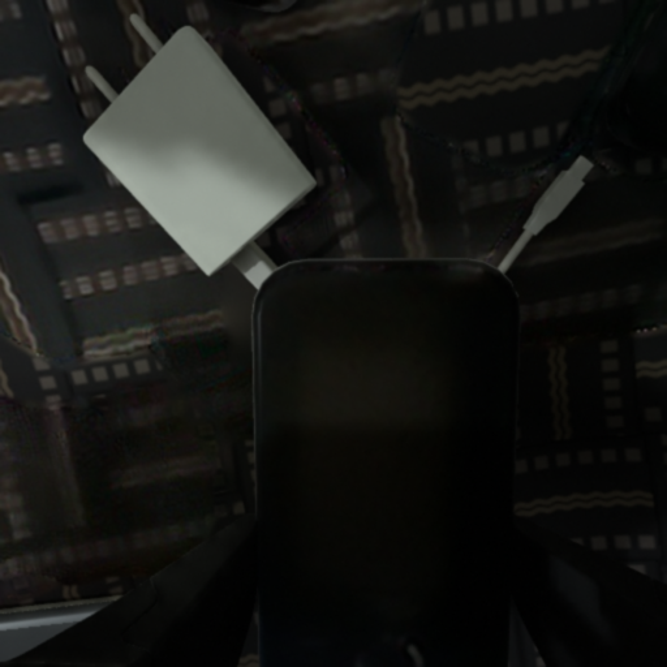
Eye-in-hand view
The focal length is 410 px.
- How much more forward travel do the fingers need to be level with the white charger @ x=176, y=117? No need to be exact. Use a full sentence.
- Along the tool axis, the white charger @ x=176, y=117 sits beyond the tool tip by 1 inch.
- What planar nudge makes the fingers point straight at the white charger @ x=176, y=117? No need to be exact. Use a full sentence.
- Aiming the tool tip at the white charger @ x=176, y=117 without moving forward requires 2 inches left and 4 inches up.
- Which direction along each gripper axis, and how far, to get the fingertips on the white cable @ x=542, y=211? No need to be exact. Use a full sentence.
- The move that takes the tool tip to the white cable @ x=542, y=211, in its own frame, is 2 inches right, 3 inches up and 2 inches forward.
